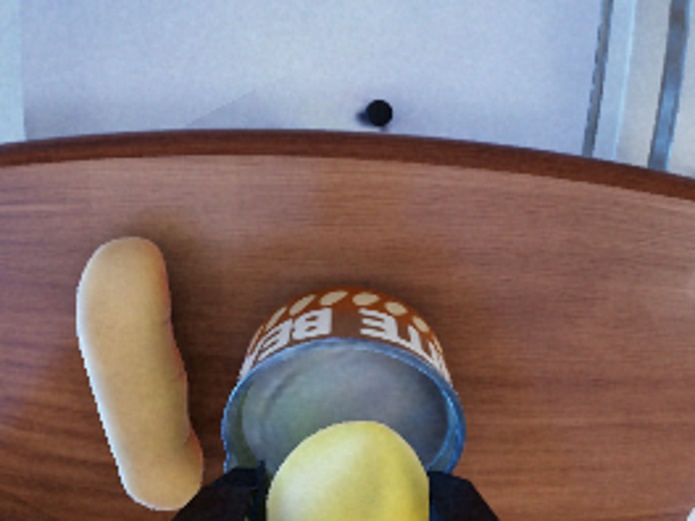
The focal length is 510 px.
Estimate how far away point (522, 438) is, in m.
0.177
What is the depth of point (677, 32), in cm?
13.1
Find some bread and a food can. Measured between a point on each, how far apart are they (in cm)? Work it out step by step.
Bread: pixel (138, 322), depth ≈ 11.9 cm
Food can: pixel (319, 309), depth ≈ 13.4 cm
Gap in the image plane ≈ 4.5 cm
Depth gap = 13.4 − 11.9 = 1.5 cm
Total distance = √(gap in the image plane² + depth gap²) = √(4.5² + 1.5²) = 4.7 cm
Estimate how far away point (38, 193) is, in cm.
12.9
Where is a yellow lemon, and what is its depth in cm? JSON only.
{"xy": [354, 480], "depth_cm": 9.9}
